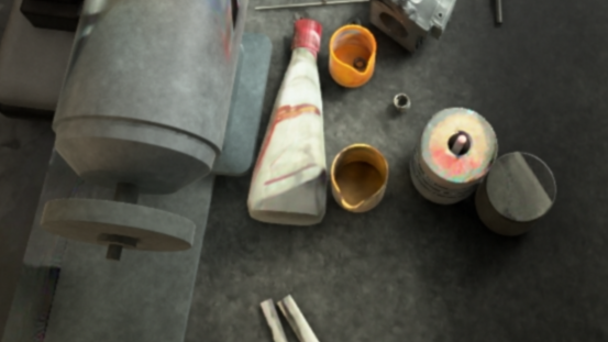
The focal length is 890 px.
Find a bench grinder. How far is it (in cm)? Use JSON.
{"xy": [135, 145], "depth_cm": 87.9}
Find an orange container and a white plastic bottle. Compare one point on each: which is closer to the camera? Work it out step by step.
Orange container: at (347, 41), depth ~ 120.8 cm
White plastic bottle: at (278, 188), depth ~ 108.6 cm
Compare the depths: 108.6 < 120.8
Closer to the camera: white plastic bottle
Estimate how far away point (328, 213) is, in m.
1.144
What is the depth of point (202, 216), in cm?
110.4
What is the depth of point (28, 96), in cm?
185.2
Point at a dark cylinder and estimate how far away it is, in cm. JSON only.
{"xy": [522, 177], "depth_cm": 109.3}
